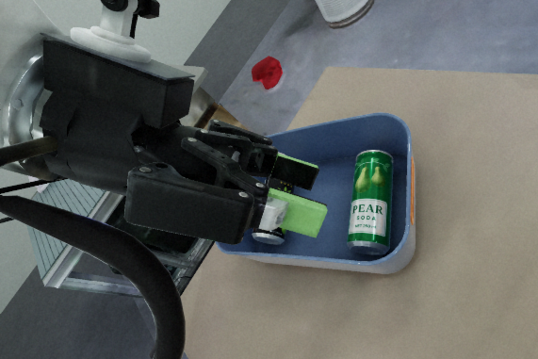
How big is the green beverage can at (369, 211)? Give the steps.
Actual span ≈ 13.8 cm
Edge pixels: (367, 254), (373, 150)
Span in pixels = sqrt((373 - 367)^2 + (254 - 150)^2) = 104 px
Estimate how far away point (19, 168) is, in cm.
15.8
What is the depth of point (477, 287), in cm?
29.1
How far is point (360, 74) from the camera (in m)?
0.523
